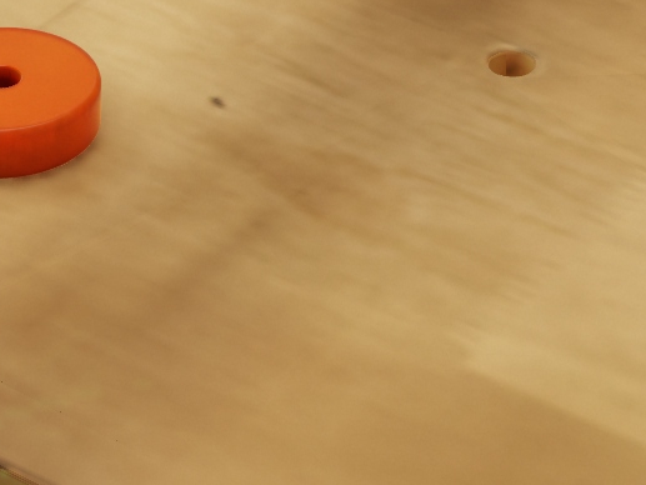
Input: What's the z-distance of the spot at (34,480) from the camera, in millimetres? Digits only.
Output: 565
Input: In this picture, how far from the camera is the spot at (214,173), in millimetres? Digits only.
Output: 637
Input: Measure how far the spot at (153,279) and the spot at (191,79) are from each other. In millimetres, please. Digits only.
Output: 64
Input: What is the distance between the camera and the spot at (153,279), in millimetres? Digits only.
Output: 610
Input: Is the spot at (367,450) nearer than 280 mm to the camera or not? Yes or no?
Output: No
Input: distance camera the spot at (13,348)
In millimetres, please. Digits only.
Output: 594
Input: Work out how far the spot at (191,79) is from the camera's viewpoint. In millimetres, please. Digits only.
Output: 662
